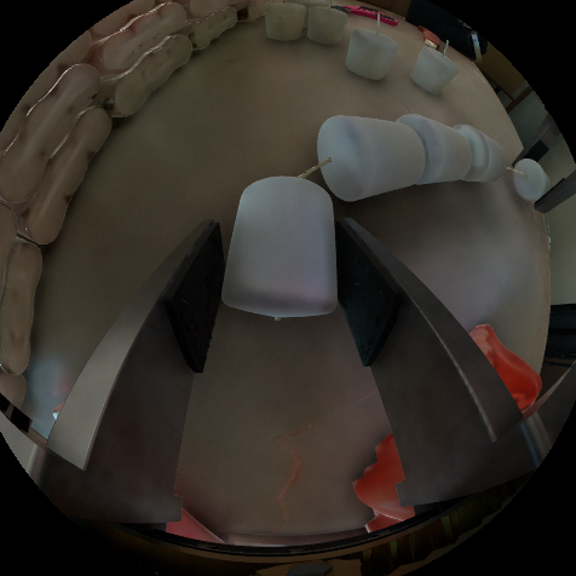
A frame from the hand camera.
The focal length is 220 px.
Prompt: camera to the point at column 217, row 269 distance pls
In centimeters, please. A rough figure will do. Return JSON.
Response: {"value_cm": 7}

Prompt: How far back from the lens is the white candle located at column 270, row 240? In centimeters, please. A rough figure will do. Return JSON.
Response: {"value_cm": 6}

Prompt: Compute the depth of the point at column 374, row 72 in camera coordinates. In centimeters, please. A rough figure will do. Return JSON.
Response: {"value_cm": 10}

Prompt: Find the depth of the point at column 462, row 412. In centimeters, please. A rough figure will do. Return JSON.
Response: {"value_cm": 2}

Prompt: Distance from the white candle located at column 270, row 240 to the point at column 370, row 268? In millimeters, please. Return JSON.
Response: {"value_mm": 26}

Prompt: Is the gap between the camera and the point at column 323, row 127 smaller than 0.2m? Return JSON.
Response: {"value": true}

